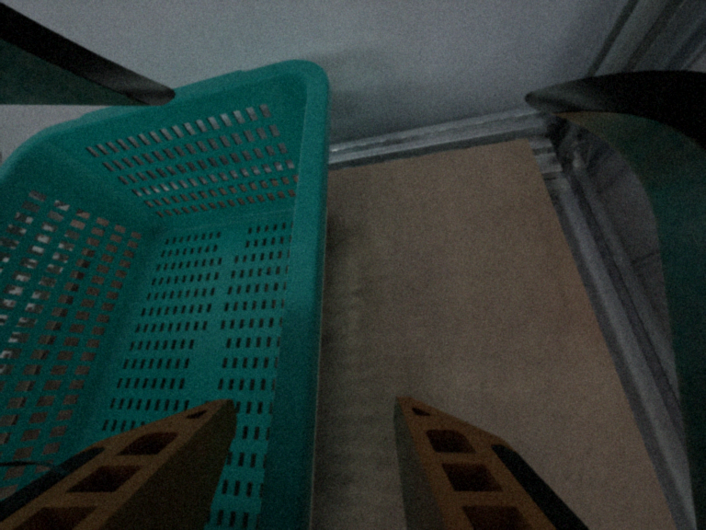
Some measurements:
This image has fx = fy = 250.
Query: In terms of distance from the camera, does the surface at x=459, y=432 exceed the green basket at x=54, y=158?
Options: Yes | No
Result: No
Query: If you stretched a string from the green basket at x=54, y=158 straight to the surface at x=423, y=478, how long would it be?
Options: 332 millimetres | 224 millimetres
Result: 332 millimetres
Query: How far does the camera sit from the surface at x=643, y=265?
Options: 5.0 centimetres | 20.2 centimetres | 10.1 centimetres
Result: 20.2 centimetres
